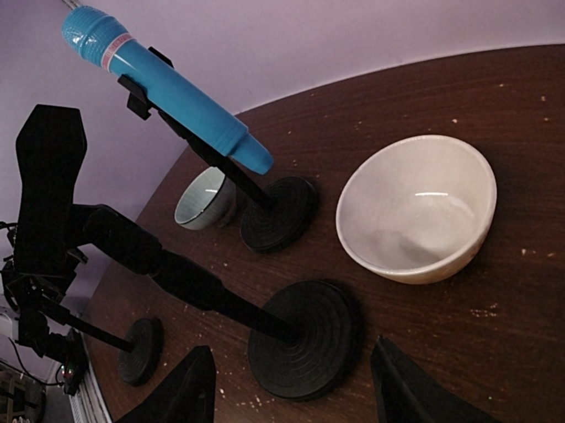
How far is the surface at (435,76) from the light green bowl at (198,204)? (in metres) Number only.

0.414

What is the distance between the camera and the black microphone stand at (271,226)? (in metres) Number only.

0.333

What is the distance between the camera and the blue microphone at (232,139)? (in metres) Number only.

0.224

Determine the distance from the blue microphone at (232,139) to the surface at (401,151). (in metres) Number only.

0.137

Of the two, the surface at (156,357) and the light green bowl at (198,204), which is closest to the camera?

surface at (156,357)

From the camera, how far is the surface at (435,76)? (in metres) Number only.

0.338

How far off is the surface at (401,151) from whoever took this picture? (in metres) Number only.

0.219

